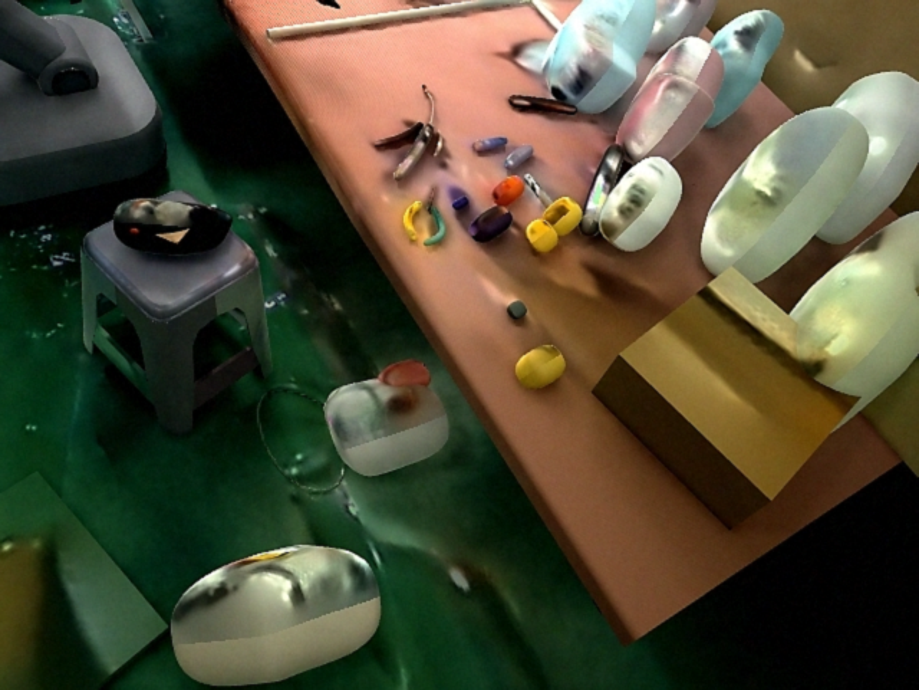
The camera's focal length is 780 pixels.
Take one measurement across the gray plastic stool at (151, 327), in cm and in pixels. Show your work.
Real size ≈ 45.8 cm
Opposite edges: (83, 330), (266, 322)
Size in the image = √((266 − 83)² + (330 − 322)²) = 183 px
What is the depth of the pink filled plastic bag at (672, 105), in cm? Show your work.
Real size ≈ 18.8 cm
Opposite edges: (641, 85), (703, 126)
Size in the image = √((703 − 641)² + (126 − 85)²) = 74 px
Depth = focal length × real size / size in the image = 780 × 18.8 / 74 = 198.2 cm
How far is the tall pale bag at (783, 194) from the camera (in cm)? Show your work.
Real size ≈ 22.1 cm
Opposite edges: (744, 161), (820, 226)
Size in the image = √((820 − 744)² + (226 − 161)²) = 100 px
Depth = focal length × real size / size in the image = 780 × 22.1 / 100 = 172.4 cm
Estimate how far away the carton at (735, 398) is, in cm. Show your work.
Real size ≈ 35.6 cm
Opposite edges: (659, 322), (801, 465)
Size in the image = √((801 − 659)² + (465 − 322)²) = 202 px
Depth = focal length × real size / size in the image = 780 × 35.6 / 202 = 137.5 cm
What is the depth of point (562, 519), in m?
1.37
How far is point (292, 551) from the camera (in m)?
1.71
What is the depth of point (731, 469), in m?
1.35
